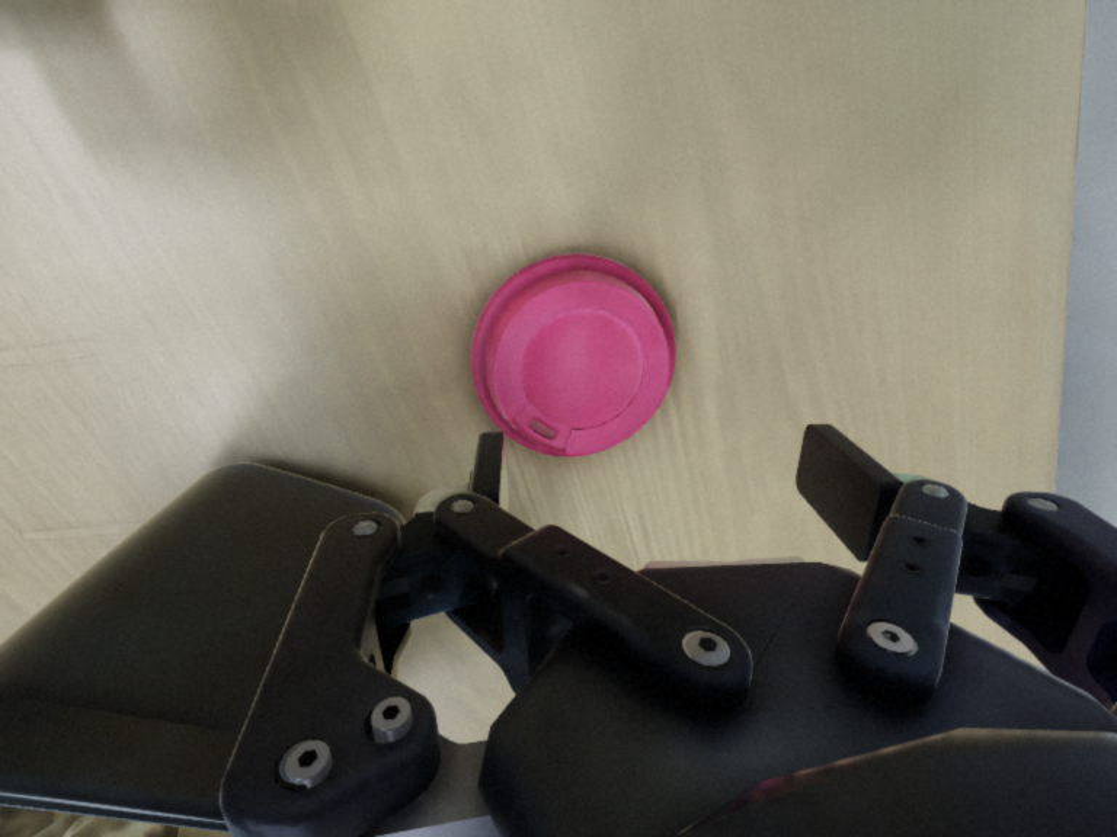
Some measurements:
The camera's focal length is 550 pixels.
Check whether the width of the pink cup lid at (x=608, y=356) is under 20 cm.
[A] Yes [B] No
A
